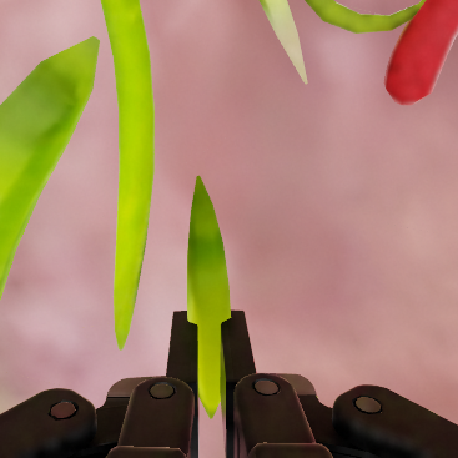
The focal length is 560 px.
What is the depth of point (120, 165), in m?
0.206
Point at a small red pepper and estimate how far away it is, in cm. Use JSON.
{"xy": [443, 6], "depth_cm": 18.5}
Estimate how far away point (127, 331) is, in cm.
22.9
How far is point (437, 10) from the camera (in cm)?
18.6
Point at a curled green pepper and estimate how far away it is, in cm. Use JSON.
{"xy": [365, 23], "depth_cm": 19.5}
